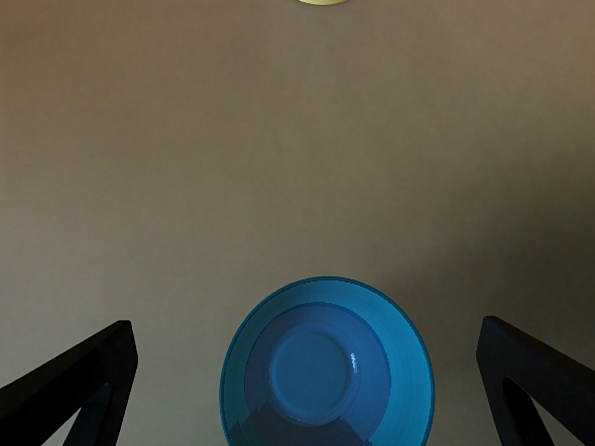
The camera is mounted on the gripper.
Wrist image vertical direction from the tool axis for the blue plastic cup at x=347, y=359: Down
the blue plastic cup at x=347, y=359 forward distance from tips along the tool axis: 61 mm
